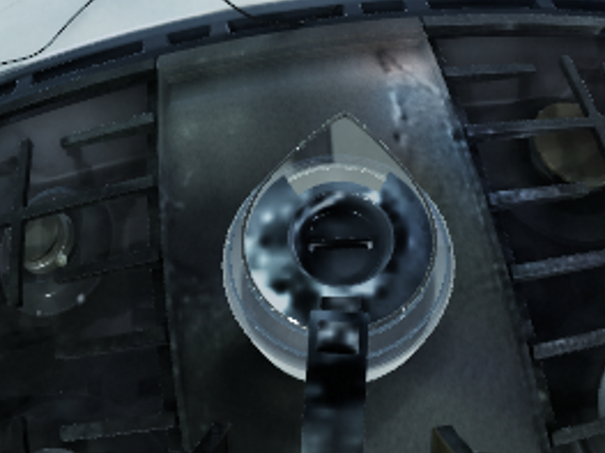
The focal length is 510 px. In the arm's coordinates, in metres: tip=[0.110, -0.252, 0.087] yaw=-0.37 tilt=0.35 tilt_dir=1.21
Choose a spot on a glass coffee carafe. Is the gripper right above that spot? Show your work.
Glass coffee carafe: at (300, 288)
Going straight down, the gripper lands at: (332, 442)
Error right in the picture ≈ -0.015 m
Error up in the picture ≈ 0.068 m
Picture right, in the arm's axes = (cos(yaw), sin(yaw)) = (cos(-0.37), sin(-0.37)) = (0.932, -0.362)
Picture up, in the arm's axes = (-sin(yaw), cos(yaw)) = (0.362, 0.932)
Move = error right × picture right + error up × picture up = -0.015 × (0.932, -0.362) + 0.068 × (0.362, 0.932) = (0.011, 0.069) m
New position = tip + move = (0.110, -0.252) + (0.011, 0.069) = (0.121, -0.183) m
Length of the move = √(0.011² + 0.069²) = 0.070 m
Lined up (within 0.02 m)? 0.070 ≥ 0.02, so no
